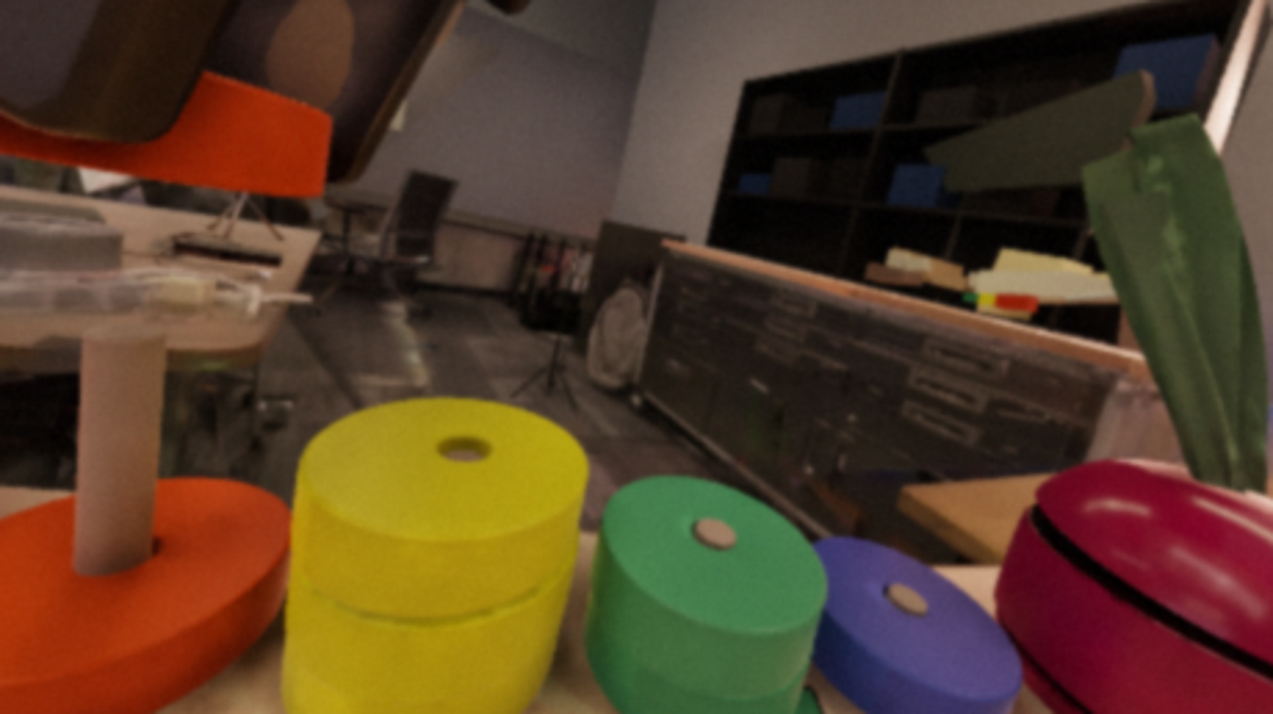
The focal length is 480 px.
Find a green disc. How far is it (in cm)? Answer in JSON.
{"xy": [679, 588], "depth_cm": 6.5}
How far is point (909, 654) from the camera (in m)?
0.08
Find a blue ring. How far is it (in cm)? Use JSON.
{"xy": [886, 671], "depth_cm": 7.4}
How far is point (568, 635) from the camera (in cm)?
7.8
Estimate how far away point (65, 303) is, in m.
0.59
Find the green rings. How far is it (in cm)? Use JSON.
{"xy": [648, 704], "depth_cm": 6.5}
